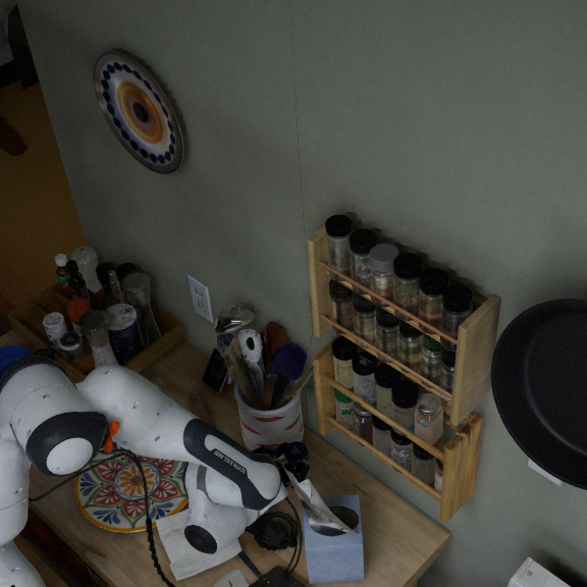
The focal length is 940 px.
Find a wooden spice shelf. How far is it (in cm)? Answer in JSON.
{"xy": [469, 336], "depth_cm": 140.8}
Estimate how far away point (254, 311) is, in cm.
199.6
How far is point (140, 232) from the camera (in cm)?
221.5
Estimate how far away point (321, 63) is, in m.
1.429
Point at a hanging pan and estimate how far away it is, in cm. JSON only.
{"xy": [579, 367], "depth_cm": 127.5}
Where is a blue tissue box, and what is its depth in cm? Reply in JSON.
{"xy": [340, 549], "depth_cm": 179.8}
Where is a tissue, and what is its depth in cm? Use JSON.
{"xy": [322, 512], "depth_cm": 168.1}
